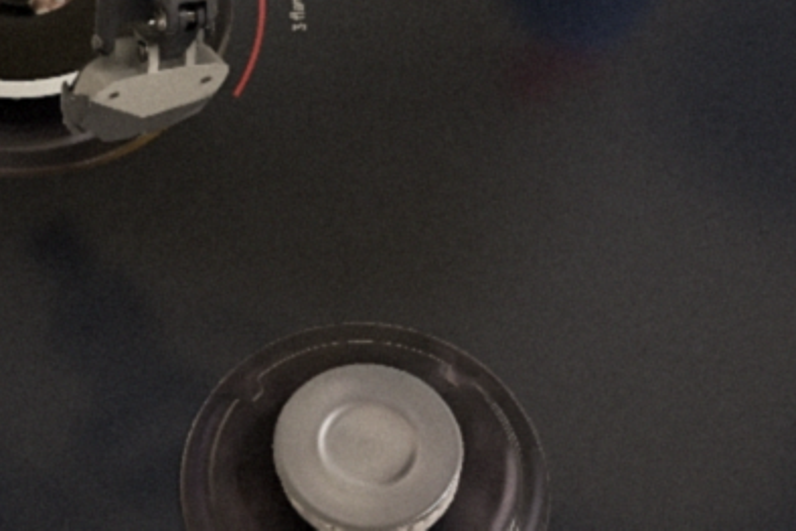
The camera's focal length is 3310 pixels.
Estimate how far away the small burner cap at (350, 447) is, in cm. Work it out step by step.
Actual span ≈ 7.5 cm
Edges: (273, 447), (461, 447)
Apparent span = 461 − 273 = 188 px
Distance from the camera = focal length × actual span ÷ apparent span = 3310 × 7.5 ÷ 188 = 132.0 cm
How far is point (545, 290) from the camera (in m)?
1.397
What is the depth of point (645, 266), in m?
1.406
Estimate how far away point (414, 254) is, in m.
1.404
